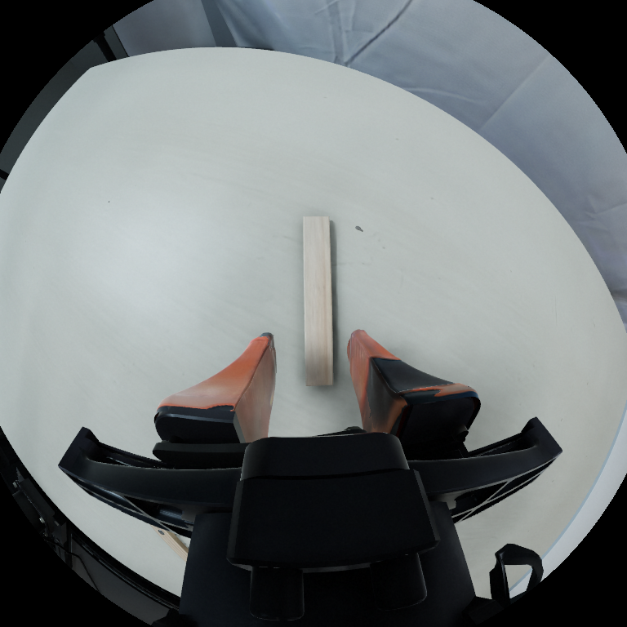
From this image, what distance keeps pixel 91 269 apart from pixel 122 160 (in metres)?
0.112

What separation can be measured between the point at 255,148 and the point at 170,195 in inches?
2.97

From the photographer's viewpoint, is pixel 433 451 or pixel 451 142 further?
pixel 451 142

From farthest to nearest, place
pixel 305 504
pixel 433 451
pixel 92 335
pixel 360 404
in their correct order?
1. pixel 92 335
2. pixel 360 404
3. pixel 433 451
4. pixel 305 504

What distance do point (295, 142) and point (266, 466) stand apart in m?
0.201

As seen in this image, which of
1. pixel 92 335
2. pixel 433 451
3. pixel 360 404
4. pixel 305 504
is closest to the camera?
pixel 305 504

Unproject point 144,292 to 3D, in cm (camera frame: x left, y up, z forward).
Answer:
(12.4, 1.5, 14.7)

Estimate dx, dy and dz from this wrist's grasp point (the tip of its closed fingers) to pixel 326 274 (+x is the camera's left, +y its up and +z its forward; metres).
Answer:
(-0.008, 0.040, 0.025)

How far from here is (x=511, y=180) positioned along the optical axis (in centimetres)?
16.5

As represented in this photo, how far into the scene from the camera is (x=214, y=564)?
19mm

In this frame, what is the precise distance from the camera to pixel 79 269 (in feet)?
0.474

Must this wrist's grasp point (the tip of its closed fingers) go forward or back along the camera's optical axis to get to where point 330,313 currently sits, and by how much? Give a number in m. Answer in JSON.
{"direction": "forward", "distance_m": 0.024}

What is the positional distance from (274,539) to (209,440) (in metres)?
0.041

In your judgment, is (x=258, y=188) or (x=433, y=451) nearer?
(x=433, y=451)

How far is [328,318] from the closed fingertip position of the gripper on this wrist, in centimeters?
2.9

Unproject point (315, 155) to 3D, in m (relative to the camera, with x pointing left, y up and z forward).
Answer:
(-0.002, 0.119, 0.156)

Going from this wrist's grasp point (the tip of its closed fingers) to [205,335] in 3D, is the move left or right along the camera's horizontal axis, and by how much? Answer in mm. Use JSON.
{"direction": "left", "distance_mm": 70}

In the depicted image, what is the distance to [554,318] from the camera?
0.161 m

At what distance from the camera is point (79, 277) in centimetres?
14.4

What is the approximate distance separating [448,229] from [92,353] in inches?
12.03

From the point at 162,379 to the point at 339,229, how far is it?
0.161 metres

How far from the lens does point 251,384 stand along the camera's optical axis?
69 mm

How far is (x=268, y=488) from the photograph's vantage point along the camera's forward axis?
0.068ft

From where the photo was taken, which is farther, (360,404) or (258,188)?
(258,188)

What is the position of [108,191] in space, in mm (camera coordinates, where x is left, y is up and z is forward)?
(192, 114, 148)

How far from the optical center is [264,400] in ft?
0.298

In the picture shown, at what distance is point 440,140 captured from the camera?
16.2 centimetres
